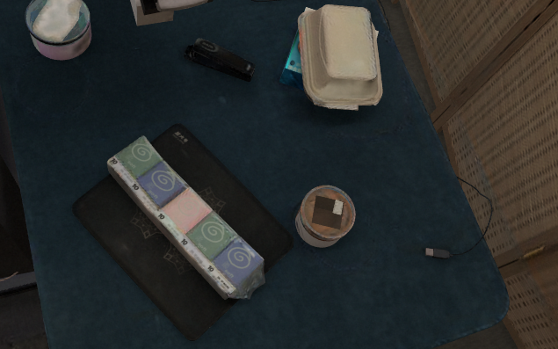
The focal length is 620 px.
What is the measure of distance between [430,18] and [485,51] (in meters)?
0.305

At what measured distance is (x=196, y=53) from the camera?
1.081 m

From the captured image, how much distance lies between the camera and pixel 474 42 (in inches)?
68.26

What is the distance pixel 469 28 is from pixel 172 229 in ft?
3.884

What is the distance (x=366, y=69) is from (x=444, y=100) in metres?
1.000

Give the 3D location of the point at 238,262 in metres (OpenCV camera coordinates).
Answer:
(-0.060, 0.129, 0.926)

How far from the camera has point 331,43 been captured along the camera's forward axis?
100.7cm

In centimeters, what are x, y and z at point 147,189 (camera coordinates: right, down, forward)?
(-20.0, 2.2, 93.7)

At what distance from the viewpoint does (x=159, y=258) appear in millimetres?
949

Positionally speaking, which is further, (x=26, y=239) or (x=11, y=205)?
(x=26, y=239)

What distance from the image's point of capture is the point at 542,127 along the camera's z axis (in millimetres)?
1483

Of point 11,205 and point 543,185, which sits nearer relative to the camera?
point 11,205

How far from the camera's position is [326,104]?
1019 millimetres

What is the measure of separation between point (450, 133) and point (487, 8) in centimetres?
41.5

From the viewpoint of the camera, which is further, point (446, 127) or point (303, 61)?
point (446, 127)

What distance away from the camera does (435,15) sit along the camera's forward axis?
1.905 metres

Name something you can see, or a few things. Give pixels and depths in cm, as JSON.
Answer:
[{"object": "black stapler", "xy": [229, 61], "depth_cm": 105.3}, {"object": "beige lidded food container", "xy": [351, 54], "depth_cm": 100.7}]

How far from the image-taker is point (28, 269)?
4.014 feet
